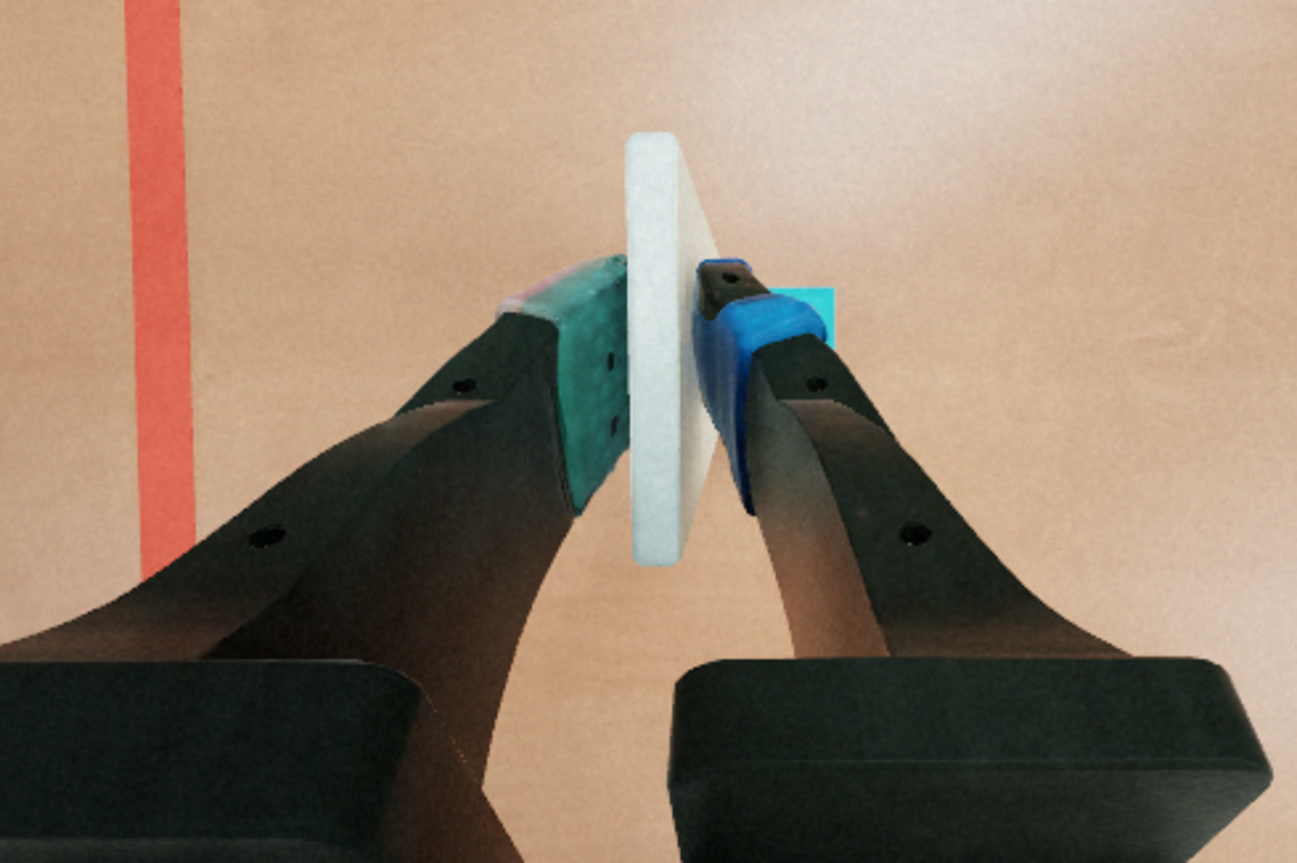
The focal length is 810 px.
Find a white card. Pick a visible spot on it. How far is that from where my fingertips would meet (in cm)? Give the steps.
Where the fingertips would meet: at (671, 285), depth ≈ 11.7 cm
White card: at (678, 454), depth ≈ 9.3 cm
Ahead = object depth - fingertip depth = 9.3 - 11.7 = -2.4 cm
Right of the fingertips ≈ 0.3 cm
Down from the fingertips ≈ 2.1 cm
Distance = √(ahead² + right² + down²) = √((-2.4)² + 0.3² + 2.1²) = 3.2 cm
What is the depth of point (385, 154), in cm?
28.0
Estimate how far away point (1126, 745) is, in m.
0.039
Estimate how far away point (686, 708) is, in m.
0.041
